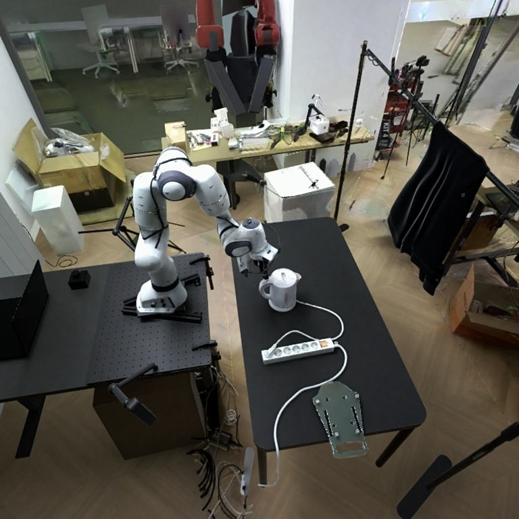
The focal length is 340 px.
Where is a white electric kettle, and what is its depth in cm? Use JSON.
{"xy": [282, 288], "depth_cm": 159.4}
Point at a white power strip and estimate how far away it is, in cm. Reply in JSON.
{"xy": [326, 343], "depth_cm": 154.4}
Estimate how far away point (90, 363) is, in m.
1.394
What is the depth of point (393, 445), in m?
1.604
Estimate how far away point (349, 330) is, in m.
1.631
